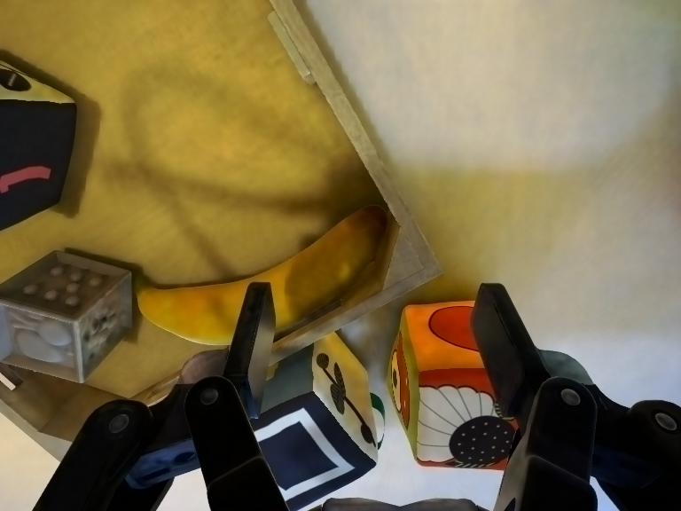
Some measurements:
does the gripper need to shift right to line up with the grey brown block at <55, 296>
no

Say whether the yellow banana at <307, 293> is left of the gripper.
yes

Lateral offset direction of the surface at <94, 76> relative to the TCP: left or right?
left

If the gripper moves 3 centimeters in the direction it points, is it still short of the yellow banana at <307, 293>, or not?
yes

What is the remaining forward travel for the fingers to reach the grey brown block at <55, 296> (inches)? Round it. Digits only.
2

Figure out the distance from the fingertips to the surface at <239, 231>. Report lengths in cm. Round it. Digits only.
15

